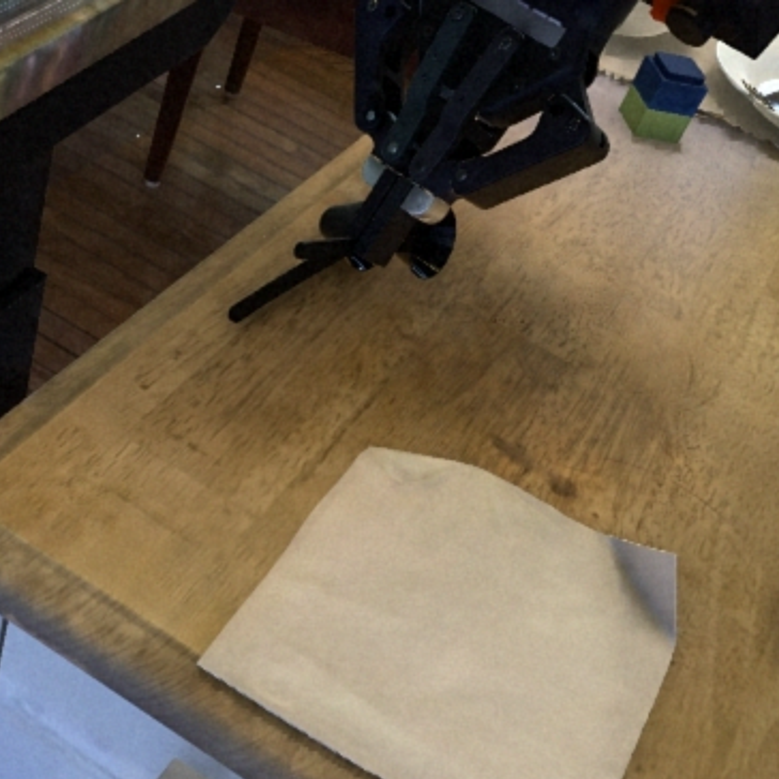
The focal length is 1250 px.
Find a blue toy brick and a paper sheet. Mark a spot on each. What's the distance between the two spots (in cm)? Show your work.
Blue toy brick: pixel (668, 95), depth ≈ 77.0 cm
Paper sheet: pixel (474, 653), depth ≈ 46.0 cm
Offset across the image ≈ 35.8 cm
Depth offset = 77.0 - 46.0 = 31.0 cm
Distance = √(offset across the image² + depth offset²) = √(35.8² + 31.0²) = 47.4 cm
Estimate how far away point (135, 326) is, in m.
0.548
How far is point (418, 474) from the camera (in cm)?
52.1
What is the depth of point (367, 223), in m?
0.536
